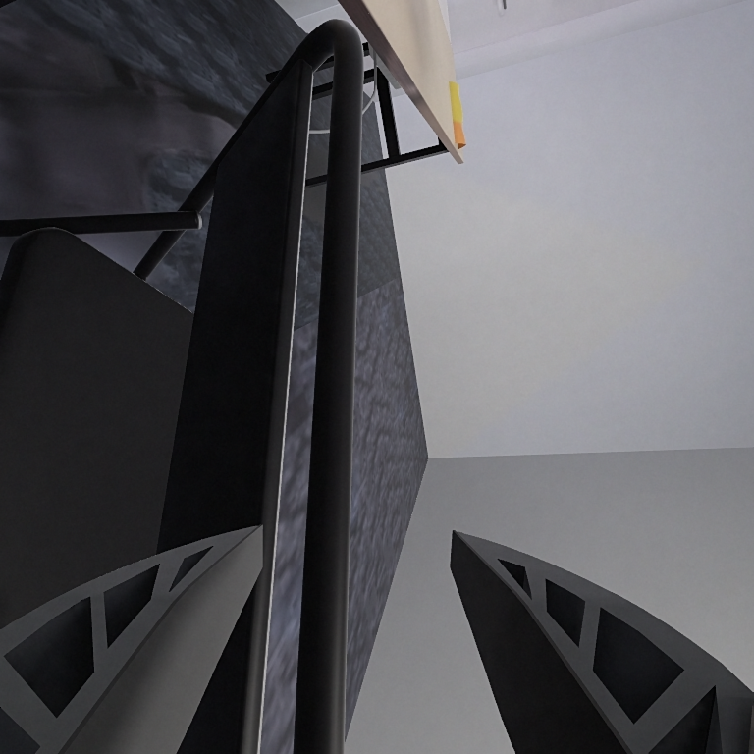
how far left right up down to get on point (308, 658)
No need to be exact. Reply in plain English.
To face point (308, 658) head-on, the hand should translate 2 centimetres to the left and 5 centimetres down.

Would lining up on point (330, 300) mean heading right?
no

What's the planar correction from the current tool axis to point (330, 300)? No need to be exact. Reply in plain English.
The in-plane displacement from the gripper axis to point (330, 300) amounts to 1 centimetre to the left and 7 centimetres up.

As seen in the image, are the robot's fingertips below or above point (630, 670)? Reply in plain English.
In the image, the robot's fingertips are above point (630, 670).

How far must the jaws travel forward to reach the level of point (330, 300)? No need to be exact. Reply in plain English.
The axial distance from the jaws to point (330, 300) is 9 centimetres.

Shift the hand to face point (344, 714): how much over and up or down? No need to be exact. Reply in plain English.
You point straight at point (344, 714) after moving 0 centimetres to the left and 7 centimetres down.

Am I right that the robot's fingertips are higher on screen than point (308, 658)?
Yes.

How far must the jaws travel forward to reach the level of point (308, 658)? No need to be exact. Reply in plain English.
Along the gripper's pointing direction, point (308, 658) lies ahead of the fingertips by 3 centimetres.

